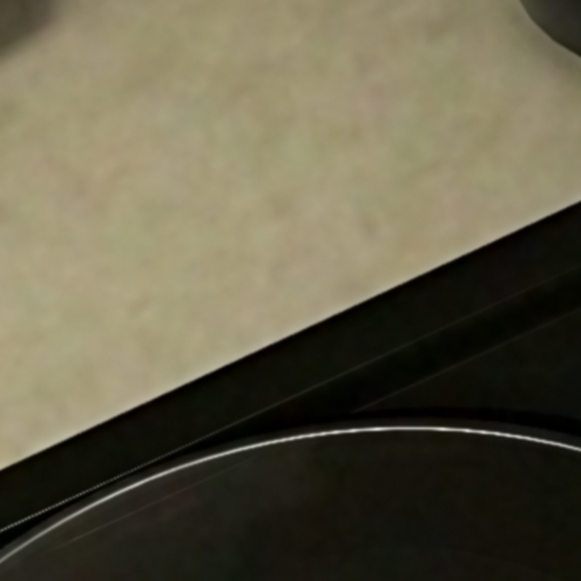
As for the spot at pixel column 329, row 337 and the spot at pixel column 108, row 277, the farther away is the spot at pixel column 108, row 277.
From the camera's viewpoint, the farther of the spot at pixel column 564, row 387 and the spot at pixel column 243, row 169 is the spot at pixel column 243, row 169.
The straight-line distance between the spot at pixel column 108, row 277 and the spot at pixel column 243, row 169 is 2 inches.
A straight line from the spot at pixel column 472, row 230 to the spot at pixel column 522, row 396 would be 3 inches long.
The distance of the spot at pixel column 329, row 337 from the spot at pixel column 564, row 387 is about 2 inches.
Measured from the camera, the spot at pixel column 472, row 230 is 24 inches away.
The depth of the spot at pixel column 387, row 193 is 25 inches.
